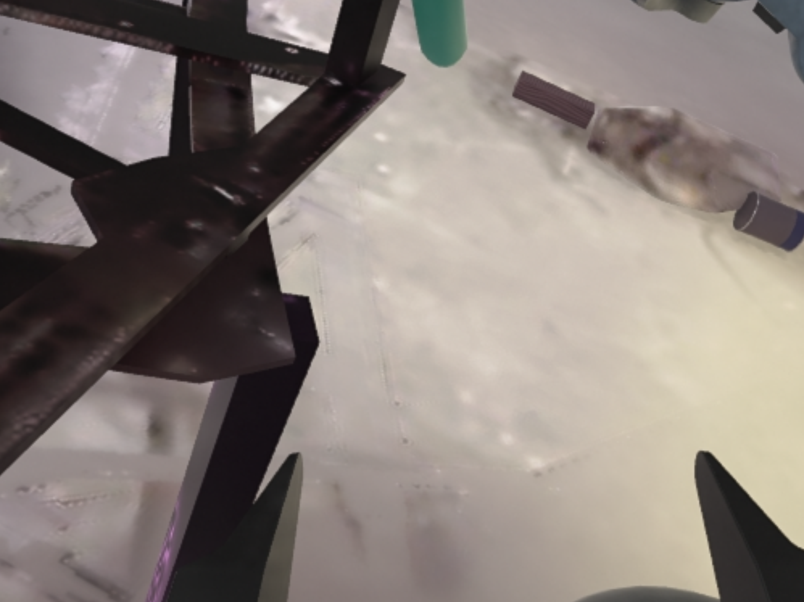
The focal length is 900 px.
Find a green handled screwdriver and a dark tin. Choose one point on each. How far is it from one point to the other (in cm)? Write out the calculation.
Green handled screwdriver: at (445, 18), depth ≈ 38.3 cm
Dark tin: at (772, 213), depth ≈ 183.1 cm
Gap across the image ≈ 65.8 cm
Depth gap = 183.1 − 38.3 = 144.8 cm
Straight-line distance = √(gap across the image² + depth gap²) = √(65.8² + 144.8²) = 159.0 cm
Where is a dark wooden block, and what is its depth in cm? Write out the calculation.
Position in the image: (550, 97)
Edges: (515, 82), (592, 117)
Size in pixels = √((592 − 515)² + (117 − 82)²) = 85 px
True size ≈ 18.0 cm
Depth = focal length × true size / size in pixels = 900 × 18.0 / 85 = 190.6 cm
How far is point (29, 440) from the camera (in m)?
0.263
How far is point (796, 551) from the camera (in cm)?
13.3
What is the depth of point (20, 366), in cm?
27.7
